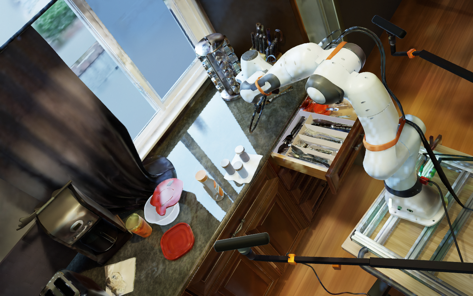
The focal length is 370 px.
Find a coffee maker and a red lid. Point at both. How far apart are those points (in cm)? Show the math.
Coffee maker: at (74, 209), depth ~ 148.4 cm
Red lid: at (181, 240), depth ~ 160.2 cm
Difference in the image plane ~ 44.3 cm
Depth difference = 160.2 - 148.4 = 11.8 cm
Total distance = sqrt(difference in the image plane**2 + depth difference**2) = sqrt(44.3**2 + 11.8**2) = 45.8 cm
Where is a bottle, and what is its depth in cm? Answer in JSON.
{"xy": [208, 187], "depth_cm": 156.5}
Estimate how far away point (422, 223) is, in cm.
135.4
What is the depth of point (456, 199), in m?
1.314
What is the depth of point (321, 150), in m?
1.758
